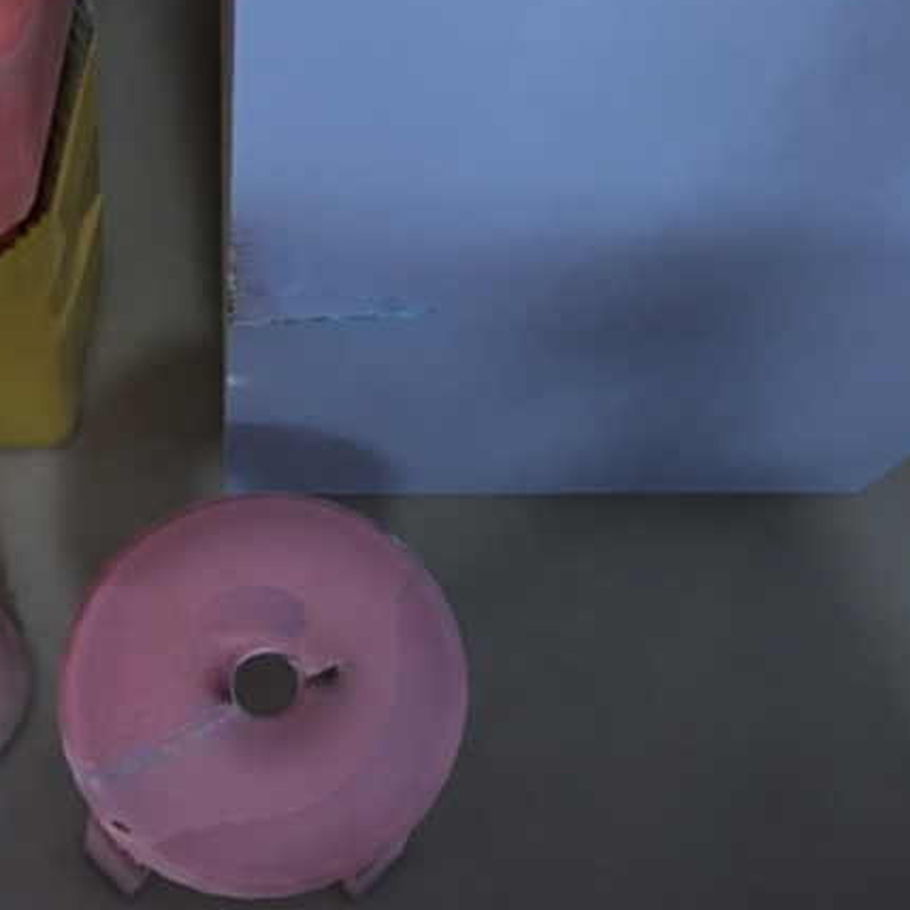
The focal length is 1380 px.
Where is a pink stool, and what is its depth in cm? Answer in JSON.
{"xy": [258, 778], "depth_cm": 73.9}
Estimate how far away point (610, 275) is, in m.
0.709
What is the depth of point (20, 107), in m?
0.600
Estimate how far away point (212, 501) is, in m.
0.789
